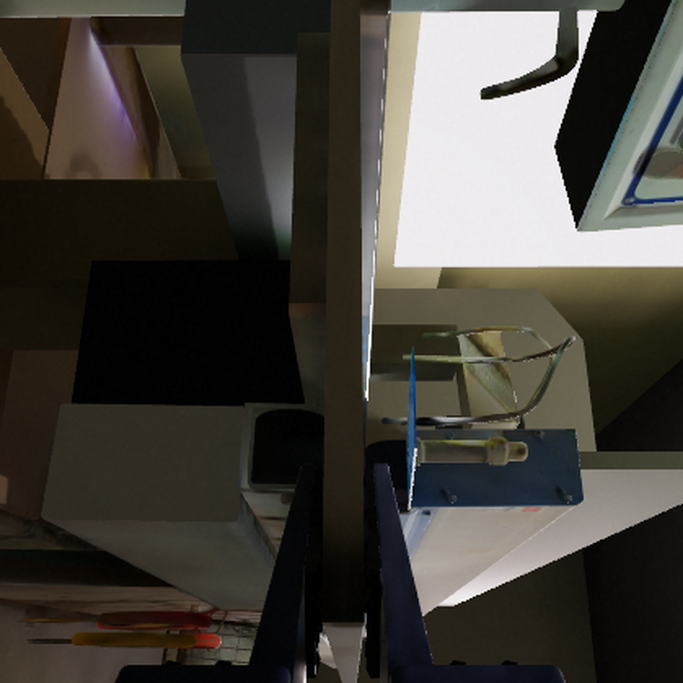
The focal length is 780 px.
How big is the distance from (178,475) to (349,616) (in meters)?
0.13

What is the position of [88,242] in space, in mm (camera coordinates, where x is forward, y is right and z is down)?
(637, -205, -81)

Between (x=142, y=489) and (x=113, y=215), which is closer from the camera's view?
(x=142, y=489)

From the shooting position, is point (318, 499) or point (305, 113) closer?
point (318, 499)

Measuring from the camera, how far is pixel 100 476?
0.913ft

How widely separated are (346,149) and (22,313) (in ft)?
1.76

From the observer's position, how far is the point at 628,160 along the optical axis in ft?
2.17

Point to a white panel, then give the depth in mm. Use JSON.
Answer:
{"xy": [349, 413], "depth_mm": 187}

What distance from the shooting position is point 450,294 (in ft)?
6.46

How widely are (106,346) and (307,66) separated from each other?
263 mm

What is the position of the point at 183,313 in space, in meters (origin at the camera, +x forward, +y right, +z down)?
(0.521, -0.105, -0.018)

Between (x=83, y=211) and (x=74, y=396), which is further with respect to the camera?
(x=83, y=211)

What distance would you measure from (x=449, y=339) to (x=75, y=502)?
33.79 inches

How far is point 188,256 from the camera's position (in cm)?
63.1

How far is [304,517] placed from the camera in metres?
0.18

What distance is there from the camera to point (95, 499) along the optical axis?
0.903 ft

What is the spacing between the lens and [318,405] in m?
0.39

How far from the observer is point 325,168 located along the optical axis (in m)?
0.30
